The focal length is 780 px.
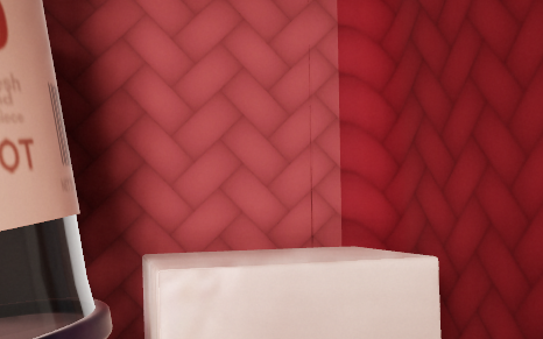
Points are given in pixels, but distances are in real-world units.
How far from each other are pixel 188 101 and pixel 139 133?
0.02 meters

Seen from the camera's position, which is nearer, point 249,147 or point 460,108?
point 460,108

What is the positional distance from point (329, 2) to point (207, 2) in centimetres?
3.5

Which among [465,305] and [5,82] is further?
[465,305]

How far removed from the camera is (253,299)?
0.16m

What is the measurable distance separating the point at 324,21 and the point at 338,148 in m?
0.04

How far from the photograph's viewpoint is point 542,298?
15.8 centimetres

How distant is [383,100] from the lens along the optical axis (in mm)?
217

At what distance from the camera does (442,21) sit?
0.19 metres

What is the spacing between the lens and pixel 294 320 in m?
0.16

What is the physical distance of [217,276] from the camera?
6.23 inches

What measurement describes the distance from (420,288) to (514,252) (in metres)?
0.02

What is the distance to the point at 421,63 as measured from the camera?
20.1cm

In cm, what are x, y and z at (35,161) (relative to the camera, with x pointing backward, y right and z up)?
(-14.6, -4.4, 0.2)

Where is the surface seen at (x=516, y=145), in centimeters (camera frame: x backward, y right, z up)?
(-16.5, 5.2, 0.5)

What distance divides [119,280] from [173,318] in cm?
5.7

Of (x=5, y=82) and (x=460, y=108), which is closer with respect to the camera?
(x=5, y=82)

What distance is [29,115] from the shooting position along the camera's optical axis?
0.15 metres

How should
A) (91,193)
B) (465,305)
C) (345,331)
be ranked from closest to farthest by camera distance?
(345,331), (465,305), (91,193)

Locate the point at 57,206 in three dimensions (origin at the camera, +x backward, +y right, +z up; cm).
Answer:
(-15.0, -4.1, -0.7)

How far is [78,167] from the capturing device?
0.21m

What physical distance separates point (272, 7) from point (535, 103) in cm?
8.8

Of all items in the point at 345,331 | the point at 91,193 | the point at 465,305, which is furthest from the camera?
the point at 91,193
